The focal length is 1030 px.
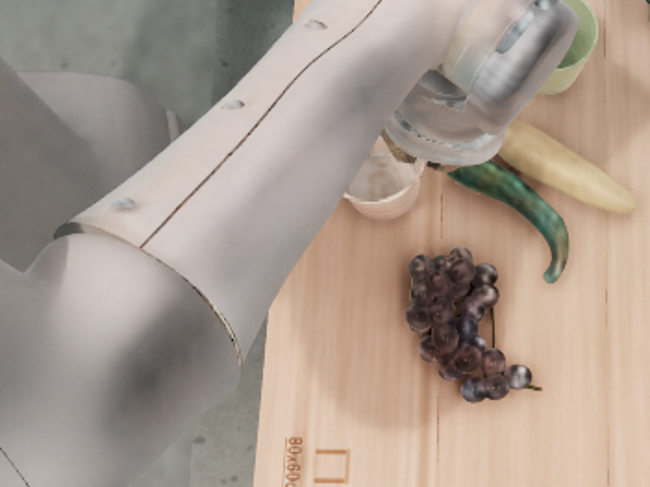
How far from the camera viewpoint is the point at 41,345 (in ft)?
1.232

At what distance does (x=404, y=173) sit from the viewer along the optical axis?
954mm

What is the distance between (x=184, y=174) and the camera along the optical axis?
1.465 feet

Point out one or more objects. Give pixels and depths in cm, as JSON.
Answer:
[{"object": "dark green curved vegetable", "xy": [513, 195], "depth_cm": 90.9}, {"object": "dark purple grapes", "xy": [428, 300], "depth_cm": 88.4}]

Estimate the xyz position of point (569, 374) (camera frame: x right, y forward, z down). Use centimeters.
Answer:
(21.1, 88.0, 11.4)

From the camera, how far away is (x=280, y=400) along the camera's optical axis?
915mm

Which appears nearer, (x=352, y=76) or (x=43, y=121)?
(x=352, y=76)

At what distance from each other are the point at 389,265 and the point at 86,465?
1.893 ft

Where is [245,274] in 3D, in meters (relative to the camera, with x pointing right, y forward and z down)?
(-0.032, 0.433, 0.013)

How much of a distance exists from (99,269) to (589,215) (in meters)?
0.608

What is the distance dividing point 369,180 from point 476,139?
0.849 ft

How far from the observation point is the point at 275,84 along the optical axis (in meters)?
0.495

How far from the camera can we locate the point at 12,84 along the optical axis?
0.945m

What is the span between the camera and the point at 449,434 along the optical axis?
883mm

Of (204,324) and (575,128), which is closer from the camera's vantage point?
(204,324)

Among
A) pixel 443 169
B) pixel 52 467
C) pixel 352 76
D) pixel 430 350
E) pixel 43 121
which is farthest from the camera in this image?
pixel 43 121

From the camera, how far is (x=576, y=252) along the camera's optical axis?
0.910 m

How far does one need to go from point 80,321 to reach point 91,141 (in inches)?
31.96
